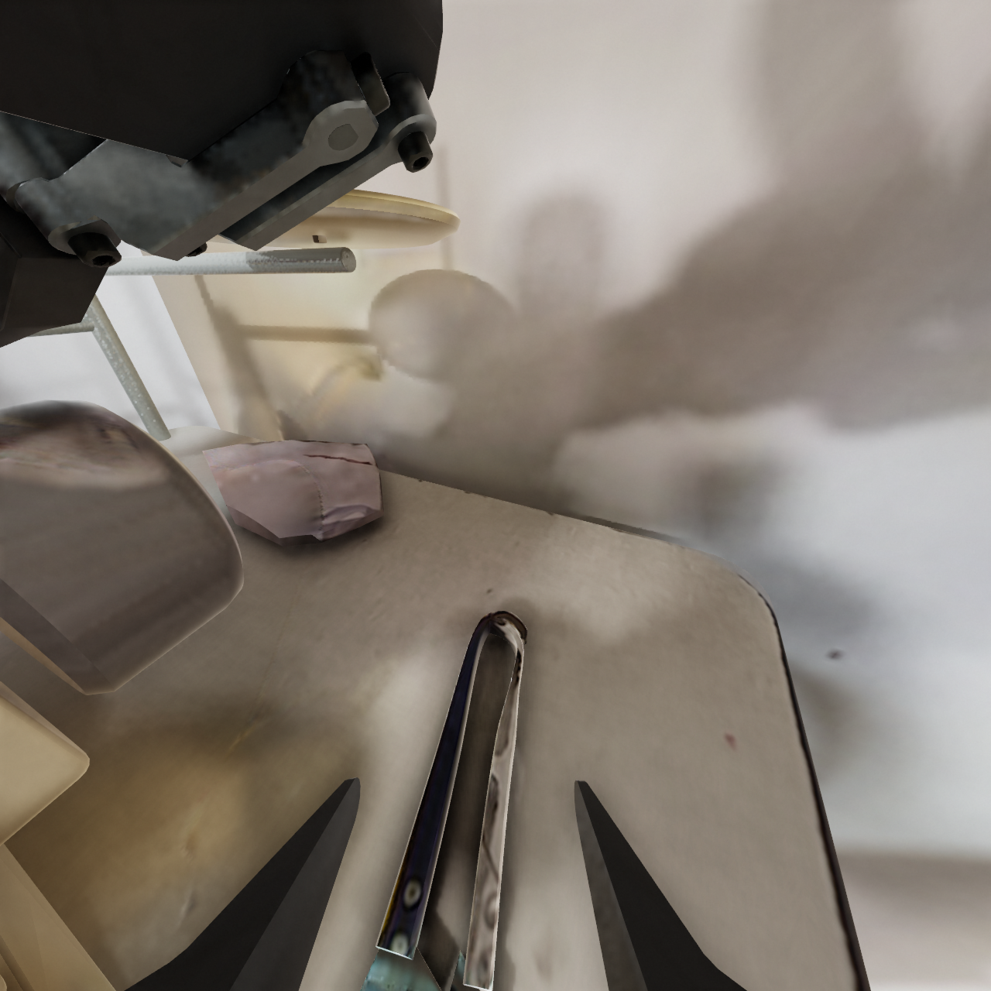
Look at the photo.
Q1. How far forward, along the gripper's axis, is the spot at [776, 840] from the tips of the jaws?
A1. 1.3 centimeters

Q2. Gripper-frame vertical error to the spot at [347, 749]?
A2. 1.6 centimeters down

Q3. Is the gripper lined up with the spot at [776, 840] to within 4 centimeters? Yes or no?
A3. no

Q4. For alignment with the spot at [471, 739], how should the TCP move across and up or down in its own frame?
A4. 0.1 centimeters to the left / 1.5 centimeters down

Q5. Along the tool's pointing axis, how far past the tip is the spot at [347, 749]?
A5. 2.9 centimeters

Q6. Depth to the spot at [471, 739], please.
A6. 9.7 centimeters

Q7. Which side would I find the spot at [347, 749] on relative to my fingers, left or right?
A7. left

